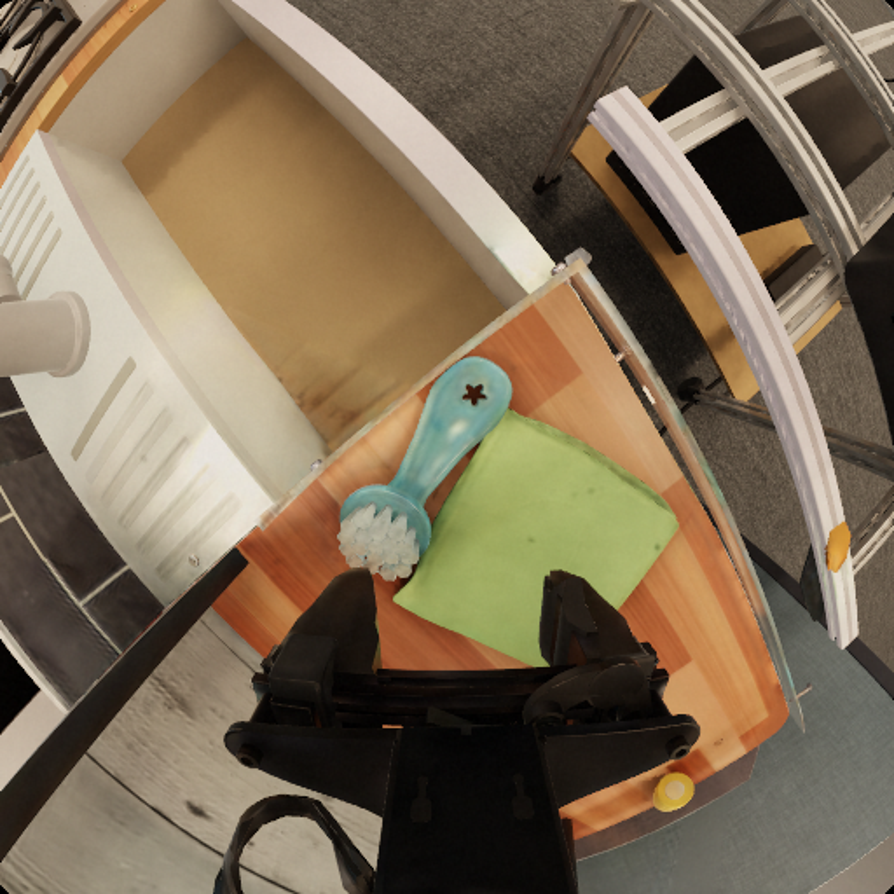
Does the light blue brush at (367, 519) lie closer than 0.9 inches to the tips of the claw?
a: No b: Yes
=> a
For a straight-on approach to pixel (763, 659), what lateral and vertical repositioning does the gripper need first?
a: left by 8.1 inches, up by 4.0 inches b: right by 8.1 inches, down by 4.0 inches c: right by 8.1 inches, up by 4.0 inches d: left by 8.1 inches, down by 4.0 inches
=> b
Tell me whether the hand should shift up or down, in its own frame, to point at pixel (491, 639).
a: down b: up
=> a
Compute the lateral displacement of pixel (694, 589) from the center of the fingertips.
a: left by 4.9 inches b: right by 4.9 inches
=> b
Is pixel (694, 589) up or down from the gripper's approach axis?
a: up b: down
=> b
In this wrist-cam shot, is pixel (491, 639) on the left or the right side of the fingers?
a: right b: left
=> a
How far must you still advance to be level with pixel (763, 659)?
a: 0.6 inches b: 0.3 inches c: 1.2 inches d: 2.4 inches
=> d
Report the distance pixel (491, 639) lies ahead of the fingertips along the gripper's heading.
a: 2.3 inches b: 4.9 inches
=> a
